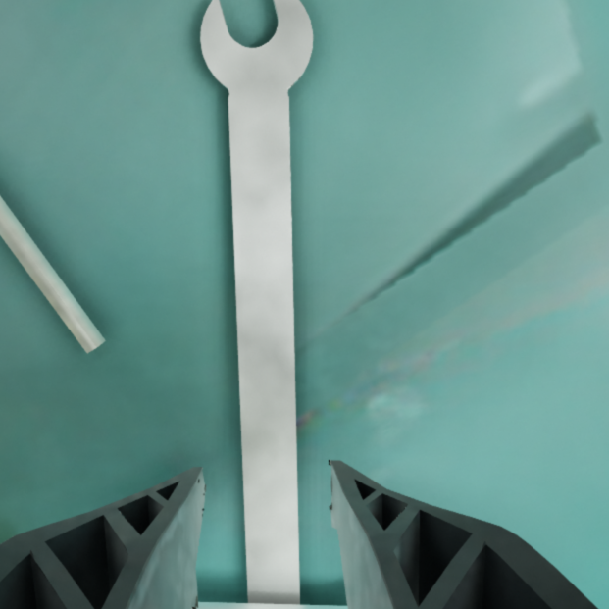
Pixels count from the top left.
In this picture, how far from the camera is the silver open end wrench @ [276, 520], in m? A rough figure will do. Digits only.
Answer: 0.13
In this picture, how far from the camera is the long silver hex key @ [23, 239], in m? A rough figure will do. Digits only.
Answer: 0.12
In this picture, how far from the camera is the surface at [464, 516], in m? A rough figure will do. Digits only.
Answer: 0.09
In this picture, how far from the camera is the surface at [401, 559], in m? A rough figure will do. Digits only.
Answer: 0.08
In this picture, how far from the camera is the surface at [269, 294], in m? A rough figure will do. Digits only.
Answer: 0.12
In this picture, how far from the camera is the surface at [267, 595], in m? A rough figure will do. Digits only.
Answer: 0.14
